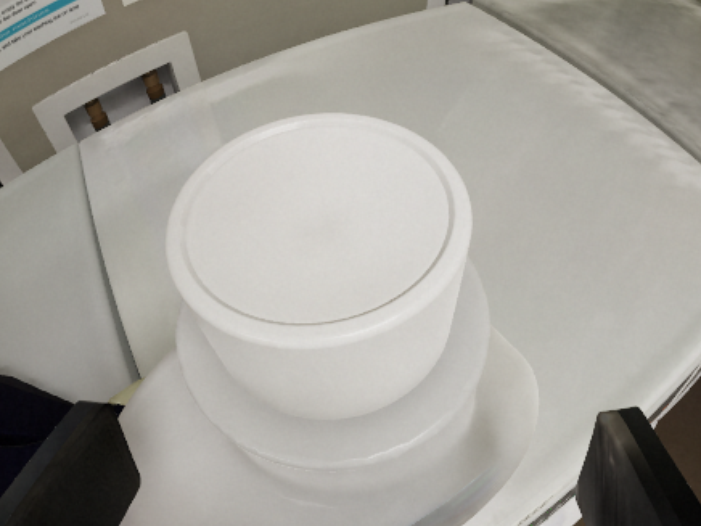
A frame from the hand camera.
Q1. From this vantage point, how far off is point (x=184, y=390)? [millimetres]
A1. ~115 mm.

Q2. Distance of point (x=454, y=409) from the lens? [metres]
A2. ~0.077 m.

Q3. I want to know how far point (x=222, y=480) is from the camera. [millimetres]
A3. ~101 mm.

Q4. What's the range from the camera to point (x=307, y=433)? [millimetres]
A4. ~76 mm.

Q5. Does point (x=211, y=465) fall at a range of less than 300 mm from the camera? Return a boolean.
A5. True

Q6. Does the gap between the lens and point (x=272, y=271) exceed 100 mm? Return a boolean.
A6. False

